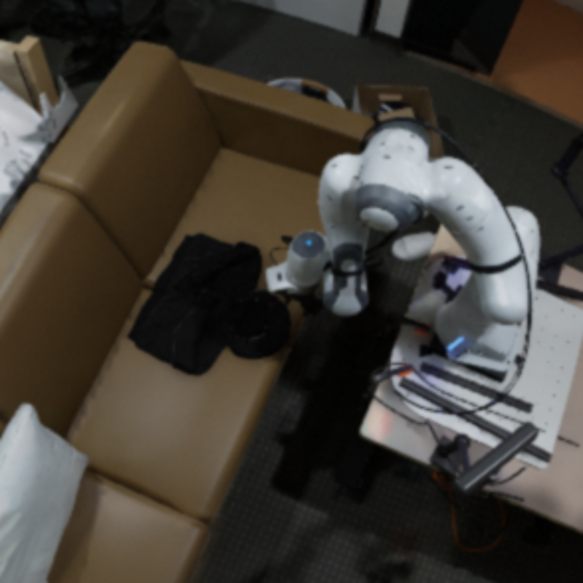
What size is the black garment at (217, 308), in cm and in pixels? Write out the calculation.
Physical size ≈ 44.6 cm
Endpoints: (158, 277), (285, 344)
Size in the image = √((285 − 158)² + (344 − 277)²) = 144 px
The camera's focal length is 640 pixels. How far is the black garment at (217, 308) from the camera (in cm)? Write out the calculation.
Depth = focal length × physical size ÷ size in the image = 640 × 44.6 ÷ 144 = 198.2 cm
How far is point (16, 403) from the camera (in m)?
1.571
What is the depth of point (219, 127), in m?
2.080
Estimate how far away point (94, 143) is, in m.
1.658
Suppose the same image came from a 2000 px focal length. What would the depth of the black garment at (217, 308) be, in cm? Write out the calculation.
Depth = focal length × physical size ÷ size in the image = 2000 × 44.6 ÷ 144 = 619.4 cm
